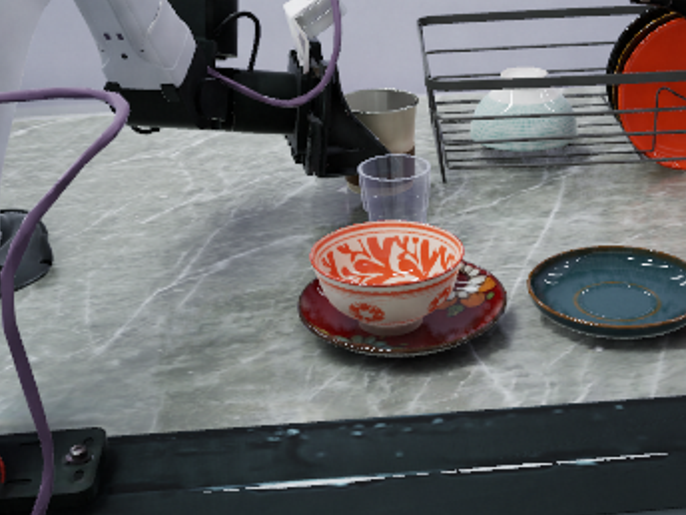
The distance between the lens and the blue grey plate at (x=651, y=294) is 90.2cm.
The direct distance between the black wire dish rack at (x=669, y=76) and point (x=150, y=206) works out to 50.7cm.
The direct distance between point (x=563, y=26) and the blue grey plate at (x=651, y=294) works out to 57.9cm.
Point (x=150, y=206) appears at a camera distance of 114.7cm.
Point (x=465, y=480) has a depth from the camera of 70.4cm.
The estimated depth of point (x=160, y=16) from the camera is 91.4cm.
